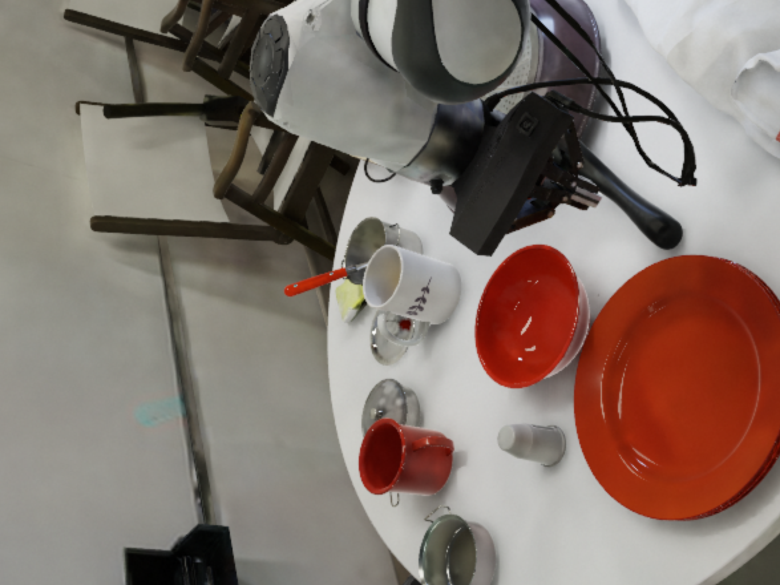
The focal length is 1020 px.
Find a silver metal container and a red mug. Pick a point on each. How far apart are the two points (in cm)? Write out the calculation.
Silver metal container: at (453, 540), depth ≈ 120.3 cm
Red mug: at (386, 467), depth ≈ 125.8 cm
Gap in the image plane ≈ 11.6 cm
Depth gap = 125.8 - 120.3 = 5.5 cm
Distance = √(gap in the image plane² + depth gap²) = √(11.6² + 5.5²) = 12.8 cm
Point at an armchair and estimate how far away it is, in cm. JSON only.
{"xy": [161, 178], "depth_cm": 245.6}
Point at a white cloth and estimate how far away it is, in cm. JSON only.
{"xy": [750, 43], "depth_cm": 97.5}
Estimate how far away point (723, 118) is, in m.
1.044
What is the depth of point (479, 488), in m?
1.192
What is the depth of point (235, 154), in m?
2.198
